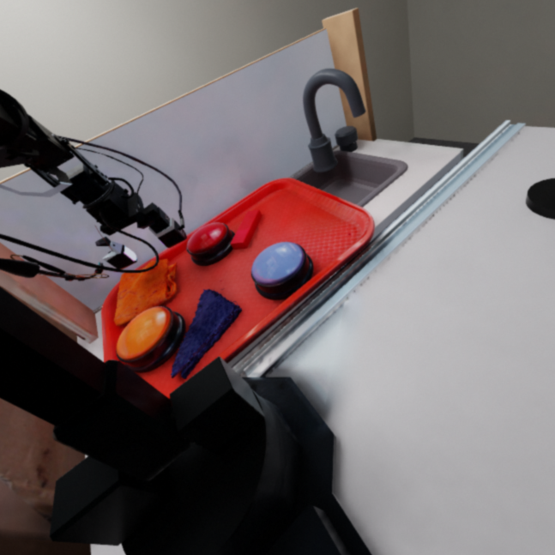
(1) What gripper opening do I need for the red button at pixel <213, 238>? Round it. Spell it out.
Solution: Eight centimetres
(2) Not the pixel distance, the real one: how far is the dark grey knob at pixel <351, 135> from the blue button at pixel <274, 280>? Round it. Spell it out.
Solution: Forty centimetres
